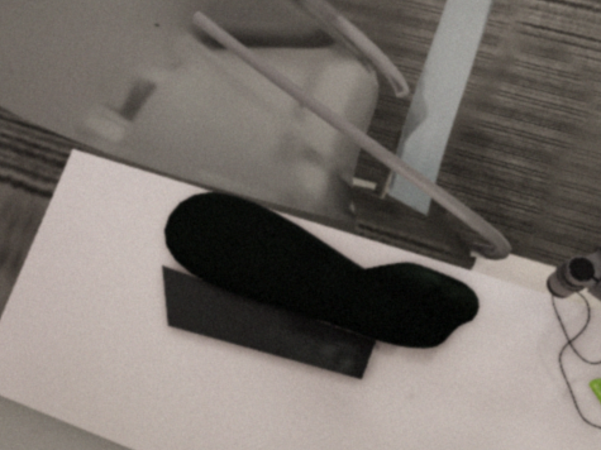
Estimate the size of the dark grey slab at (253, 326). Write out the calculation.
Real size ≈ 48.8 cm
Opposite edges: (164, 295), (366, 366)
Size in the image = √((366 - 164)² + (366 - 295)²) = 214 px
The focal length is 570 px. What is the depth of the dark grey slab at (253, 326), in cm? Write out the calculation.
Distance = focal length × real size / size in the image = 570 × 48.8 / 214 = 130.0 cm
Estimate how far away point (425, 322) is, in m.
1.200
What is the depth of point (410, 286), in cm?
121.4
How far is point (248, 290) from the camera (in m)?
1.261
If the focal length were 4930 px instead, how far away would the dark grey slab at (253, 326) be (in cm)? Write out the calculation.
Distance = focal length × real size / size in the image = 4930 × 48.8 / 214 = 1124.2 cm
